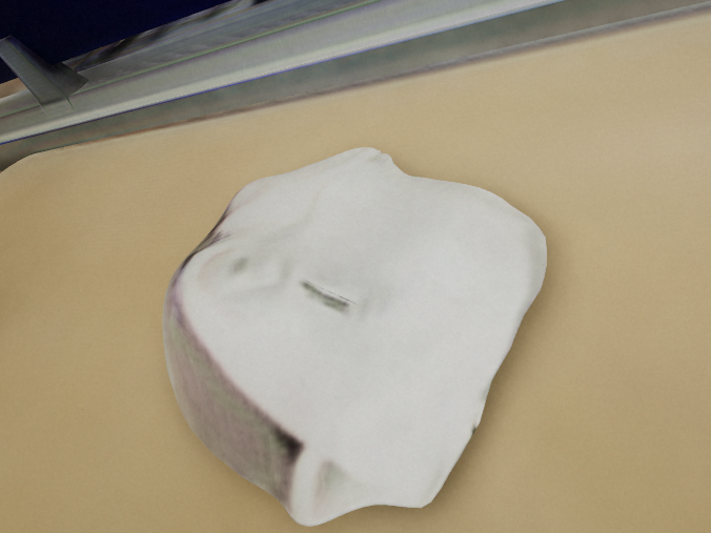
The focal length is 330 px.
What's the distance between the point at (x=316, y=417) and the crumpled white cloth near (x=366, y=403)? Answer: 1.8 centimeters
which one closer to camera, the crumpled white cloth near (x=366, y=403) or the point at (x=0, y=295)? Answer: the crumpled white cloth near (x=366, y=403)
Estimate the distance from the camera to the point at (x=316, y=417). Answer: 12.4 centimeters
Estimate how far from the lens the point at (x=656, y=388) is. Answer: 10.7 centimeters
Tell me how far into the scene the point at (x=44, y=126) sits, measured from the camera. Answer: 51.3 centimeters
